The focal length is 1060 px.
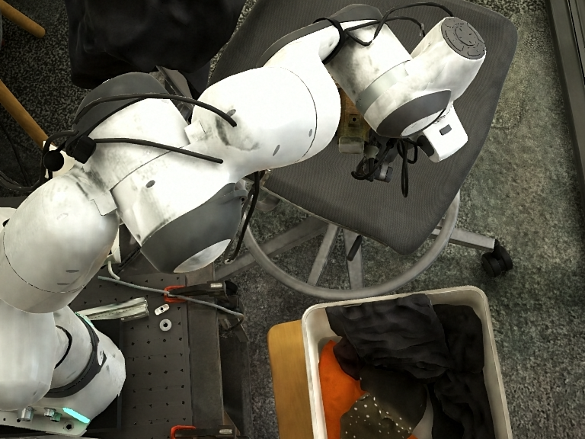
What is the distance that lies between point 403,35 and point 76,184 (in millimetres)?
1005

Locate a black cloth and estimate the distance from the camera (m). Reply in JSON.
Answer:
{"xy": [411, 349], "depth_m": 1.692}

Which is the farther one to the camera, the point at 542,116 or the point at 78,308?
the point at 542,116

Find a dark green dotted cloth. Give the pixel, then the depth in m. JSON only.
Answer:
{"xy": [368, 408], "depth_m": 1.655}

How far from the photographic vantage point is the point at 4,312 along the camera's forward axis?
49.30 inches

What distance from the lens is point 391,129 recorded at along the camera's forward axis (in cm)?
134.7

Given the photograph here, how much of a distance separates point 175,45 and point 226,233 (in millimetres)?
563

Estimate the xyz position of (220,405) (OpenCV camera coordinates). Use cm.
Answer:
(-11.1, 28.8, 163.9)

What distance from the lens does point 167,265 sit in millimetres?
1074

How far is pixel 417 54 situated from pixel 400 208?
0.479 meters

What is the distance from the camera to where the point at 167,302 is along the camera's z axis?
169.5 centimetres

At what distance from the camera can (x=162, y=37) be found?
153.9 cm

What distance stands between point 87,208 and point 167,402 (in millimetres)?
633

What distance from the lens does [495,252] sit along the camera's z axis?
2.483 metres

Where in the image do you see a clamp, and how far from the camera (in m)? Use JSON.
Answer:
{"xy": [222, 299], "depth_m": 1.718}

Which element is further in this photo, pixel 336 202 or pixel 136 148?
pixel 336 202

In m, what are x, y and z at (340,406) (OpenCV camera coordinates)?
(0.077, 0.304, 1.723)

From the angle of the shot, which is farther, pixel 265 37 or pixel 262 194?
pixel 262 194

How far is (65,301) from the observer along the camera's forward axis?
1.181 metres

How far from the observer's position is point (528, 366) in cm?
245.5
